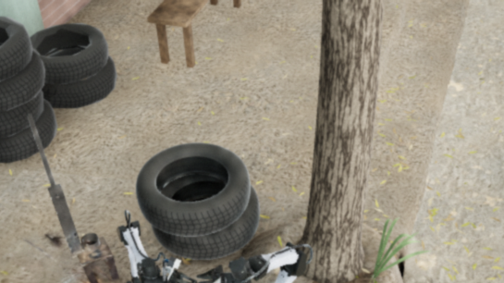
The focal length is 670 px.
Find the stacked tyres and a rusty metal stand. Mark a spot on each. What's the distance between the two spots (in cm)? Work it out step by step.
Stacked tyres: at (178, 176), depth: about 368.3 cm
Rusty metal stand: at (86, 252), depth: about 335.3 cm
Difference across the image: about 58.4 cm
Depth difference = 368.3 - 335.3 = 33.0 cm
Straight-line distance = sqrt(difference across the image^2 + depth difference^2) = sqrt(58.4^2 + 33.0^2) = 67.1 cm
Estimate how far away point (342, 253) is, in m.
3.138
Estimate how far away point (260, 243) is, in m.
3.480
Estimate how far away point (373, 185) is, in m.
4.063
